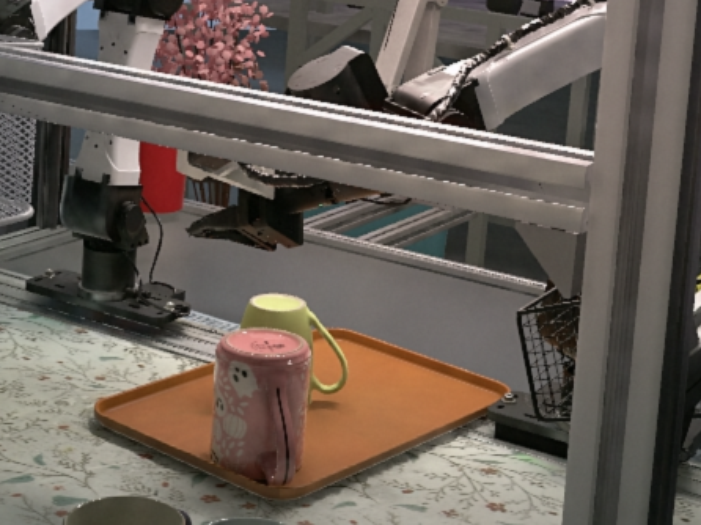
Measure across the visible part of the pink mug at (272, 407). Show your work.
True size ≈ 8.6 cm
Opposite edges: (212, 402), (306, 410)
Apparent size = sqrt((306 - 212)^2 + (410 - 402)^2) = 94 px
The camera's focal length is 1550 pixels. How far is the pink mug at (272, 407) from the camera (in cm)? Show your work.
Depth = focal length * true size / apparent size = 1550 * 8.6 / 94 = 141.8 cm
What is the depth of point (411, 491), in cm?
142.5
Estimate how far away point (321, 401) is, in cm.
160.8
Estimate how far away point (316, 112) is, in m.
0.724
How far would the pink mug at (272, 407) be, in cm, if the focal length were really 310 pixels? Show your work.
Depth = focal length * true size / apparent size = 310 * 8.6 / 94 = 28.4 cm
